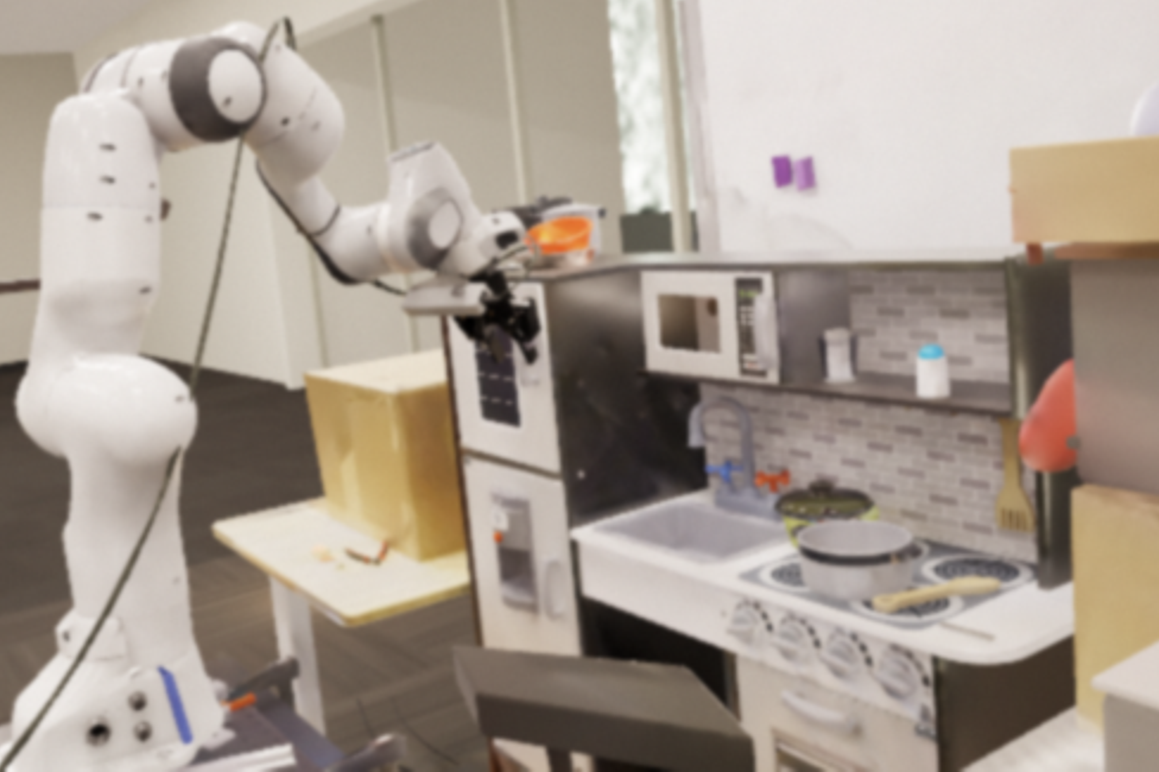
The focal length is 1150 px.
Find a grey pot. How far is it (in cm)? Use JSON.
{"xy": [877, 554], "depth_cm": 126.3}
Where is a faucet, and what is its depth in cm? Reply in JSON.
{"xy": [713, 400], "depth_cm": 164.0}
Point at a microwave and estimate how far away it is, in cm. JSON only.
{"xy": [706, 309], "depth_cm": 160.2}
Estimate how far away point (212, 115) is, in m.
1.096
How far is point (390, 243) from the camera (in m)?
1.427
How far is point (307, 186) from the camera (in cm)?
140.9
